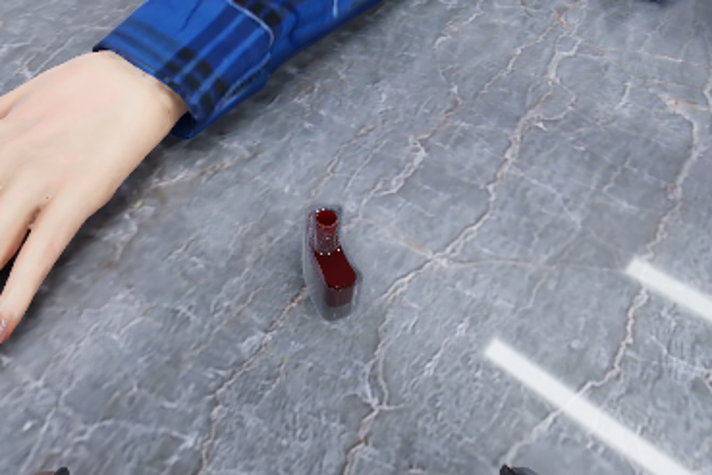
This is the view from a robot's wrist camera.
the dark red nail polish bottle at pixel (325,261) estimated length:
5 cm
